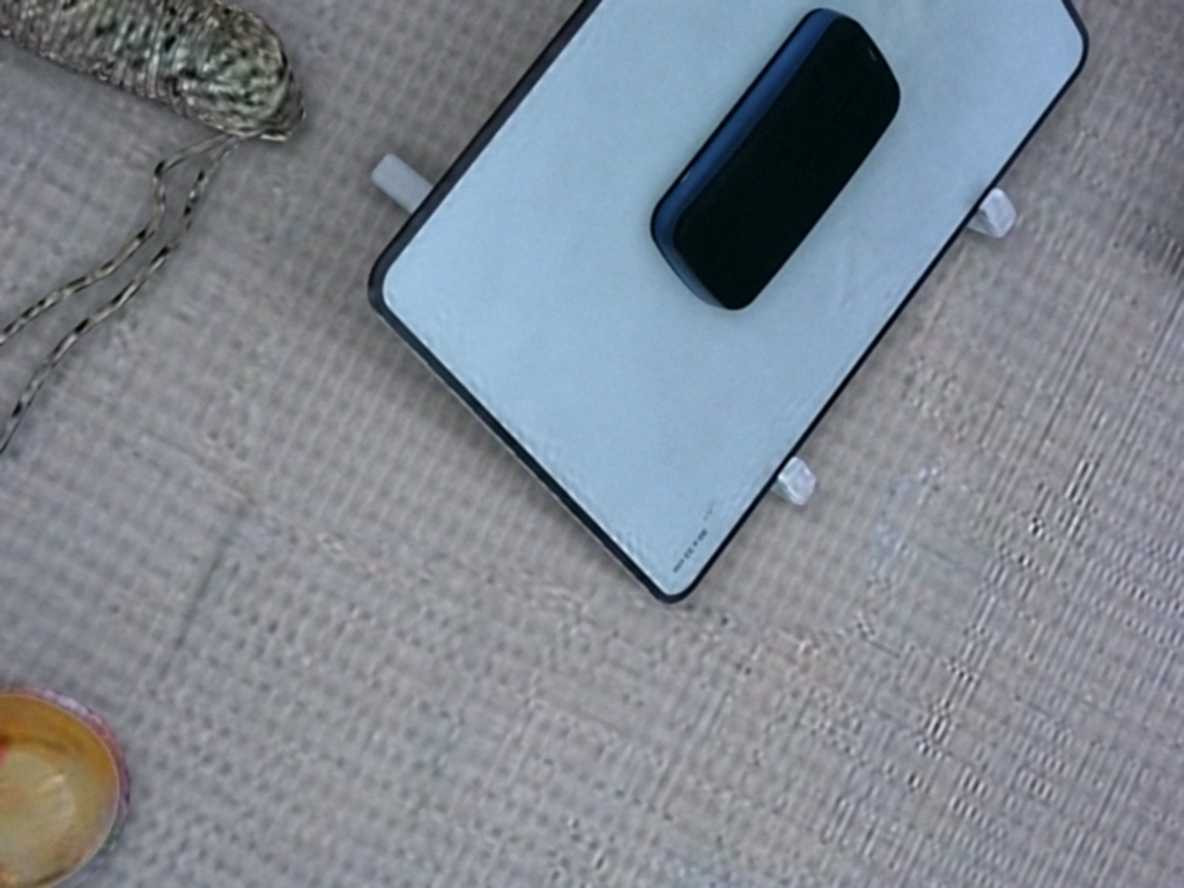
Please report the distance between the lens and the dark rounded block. Around 90.8cm
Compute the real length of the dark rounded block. Around 11.5cm
